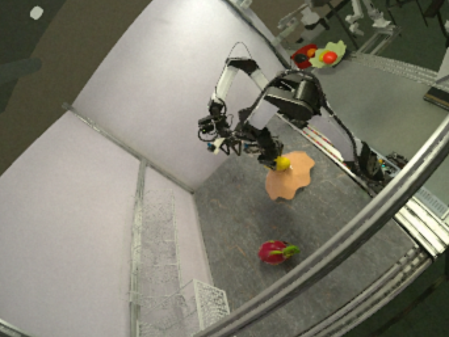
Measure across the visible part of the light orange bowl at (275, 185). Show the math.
Real size ≈ 23.4 cm
Edges: (269, 195), (308, 156)
Apparent size = √((308 - 269)² + (195 - 156)²) = 55 px
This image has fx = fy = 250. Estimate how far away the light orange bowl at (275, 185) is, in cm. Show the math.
Distance from the camera = focal length · real size / apparent size = 250 · 23.4 / 55 = 106.4 cm
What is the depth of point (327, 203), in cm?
82.9
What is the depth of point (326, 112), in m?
0.562
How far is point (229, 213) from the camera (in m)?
1.221
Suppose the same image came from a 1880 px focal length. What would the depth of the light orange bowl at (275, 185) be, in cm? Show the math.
Distance from the camera = focal length · real size / apparent size = 1880 · 23.4 / 55 = 799.9 cm
